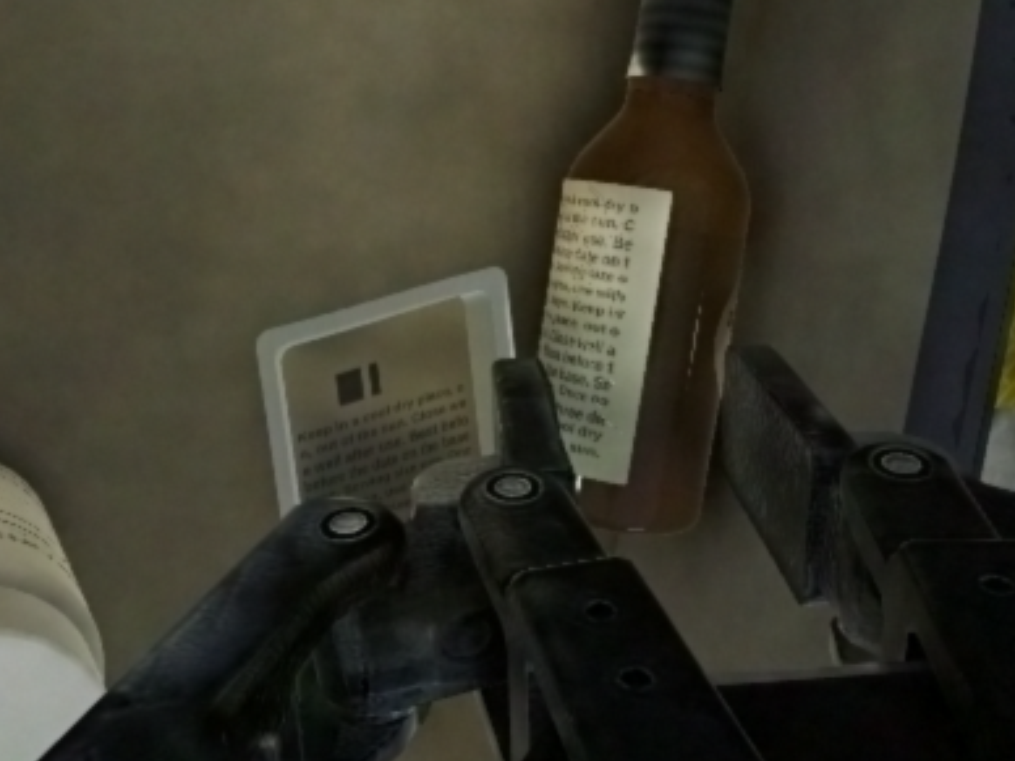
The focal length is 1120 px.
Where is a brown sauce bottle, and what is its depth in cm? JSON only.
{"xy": [626, 445], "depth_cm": 29.1}
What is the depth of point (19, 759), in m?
0.18
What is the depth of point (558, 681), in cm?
8.8
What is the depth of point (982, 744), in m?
0.08
